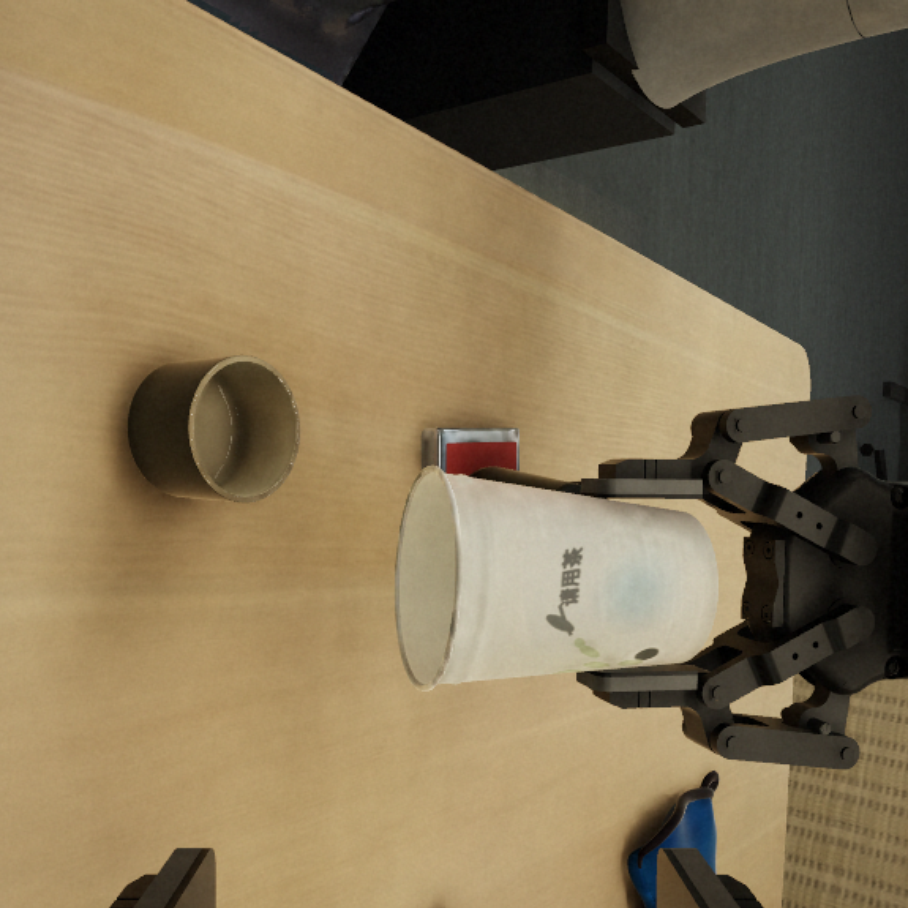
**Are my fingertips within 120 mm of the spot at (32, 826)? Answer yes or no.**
no

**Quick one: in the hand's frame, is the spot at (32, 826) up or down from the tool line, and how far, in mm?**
44 mm down

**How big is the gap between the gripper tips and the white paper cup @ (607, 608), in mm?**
roughly 130 mm

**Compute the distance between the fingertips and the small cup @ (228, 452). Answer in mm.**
roughly 250 mm

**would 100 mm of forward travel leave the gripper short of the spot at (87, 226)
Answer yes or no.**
yes

